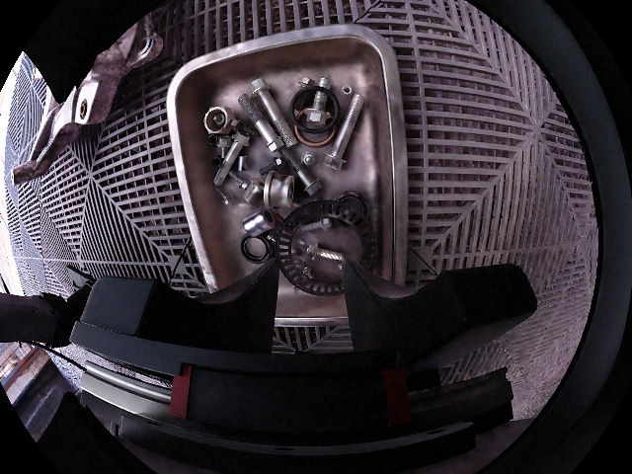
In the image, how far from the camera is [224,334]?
6.2cm

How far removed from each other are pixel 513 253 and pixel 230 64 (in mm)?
346

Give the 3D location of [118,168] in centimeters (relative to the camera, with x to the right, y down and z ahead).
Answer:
(-26.3, -9.2, 23.4)

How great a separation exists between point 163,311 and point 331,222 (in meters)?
0.184

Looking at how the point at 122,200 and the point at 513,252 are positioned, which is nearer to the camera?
the point at 513,252

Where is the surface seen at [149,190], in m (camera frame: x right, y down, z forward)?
(-0.200, -0.056, 0.236)

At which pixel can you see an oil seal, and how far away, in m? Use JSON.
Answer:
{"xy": [355, 194], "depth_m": 0.199}

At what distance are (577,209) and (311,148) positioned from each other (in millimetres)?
348

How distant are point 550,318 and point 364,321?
0.419 metres

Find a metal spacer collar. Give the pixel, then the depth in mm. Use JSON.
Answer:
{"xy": [283, 190], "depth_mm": 182}

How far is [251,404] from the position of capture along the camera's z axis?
0.024 m

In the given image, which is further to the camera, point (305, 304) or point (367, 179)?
point (305, 304)

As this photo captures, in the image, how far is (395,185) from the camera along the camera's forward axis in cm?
16.8

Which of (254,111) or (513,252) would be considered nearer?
(254,111)

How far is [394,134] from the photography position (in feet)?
0.506

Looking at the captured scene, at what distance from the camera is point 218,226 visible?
0.224 meters

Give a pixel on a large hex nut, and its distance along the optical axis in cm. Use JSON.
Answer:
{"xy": [212, 110], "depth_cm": 17.4}

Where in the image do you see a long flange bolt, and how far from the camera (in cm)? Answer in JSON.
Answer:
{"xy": [279, 121], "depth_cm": 17.7}

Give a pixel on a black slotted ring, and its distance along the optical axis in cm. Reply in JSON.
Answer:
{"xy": [277, 239], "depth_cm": 21.6}

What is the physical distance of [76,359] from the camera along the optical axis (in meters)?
0.573

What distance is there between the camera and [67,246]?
0.954 feet

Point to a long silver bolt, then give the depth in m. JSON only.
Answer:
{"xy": [357, 101], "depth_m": 0.166}

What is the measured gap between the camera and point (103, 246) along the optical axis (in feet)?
0.899
